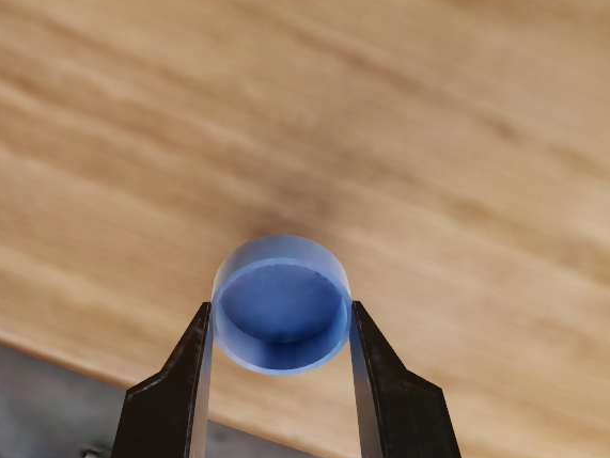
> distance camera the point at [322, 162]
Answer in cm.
16.6 centimeters or so.
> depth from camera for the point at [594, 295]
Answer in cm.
Its depth is about 18.8 centimeters.
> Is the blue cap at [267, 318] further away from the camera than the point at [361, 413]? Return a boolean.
True
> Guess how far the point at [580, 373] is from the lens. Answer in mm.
The point at [580, 373] sits about 201 millimeters away.
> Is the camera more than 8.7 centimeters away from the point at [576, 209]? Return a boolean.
True
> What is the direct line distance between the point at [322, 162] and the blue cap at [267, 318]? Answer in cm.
About 4.0 centimeters, straight-line.
